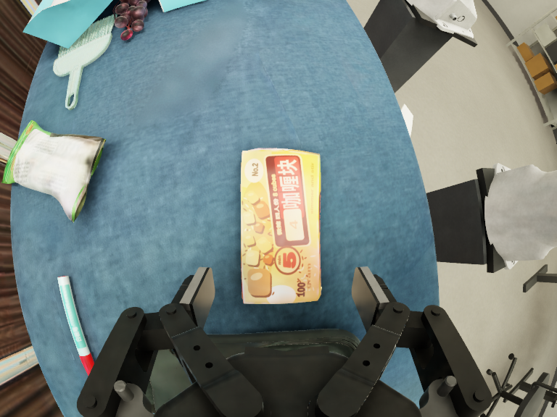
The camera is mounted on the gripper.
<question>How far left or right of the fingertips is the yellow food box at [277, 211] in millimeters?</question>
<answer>left 4 millimetres</answer>
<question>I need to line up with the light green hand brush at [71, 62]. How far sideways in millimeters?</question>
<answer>left 323 millimetres</answer>
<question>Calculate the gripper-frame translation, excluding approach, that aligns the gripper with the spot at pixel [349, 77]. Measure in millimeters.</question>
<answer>right 93 millimetres / up 167 millimetres</answer>
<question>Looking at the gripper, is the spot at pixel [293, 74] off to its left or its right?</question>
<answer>right</answer>
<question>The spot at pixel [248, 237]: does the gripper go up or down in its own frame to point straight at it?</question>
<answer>down</answer>
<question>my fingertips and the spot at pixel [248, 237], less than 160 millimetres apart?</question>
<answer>yep</answer>
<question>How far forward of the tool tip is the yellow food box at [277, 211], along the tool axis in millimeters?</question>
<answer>96 millimetres</answer>
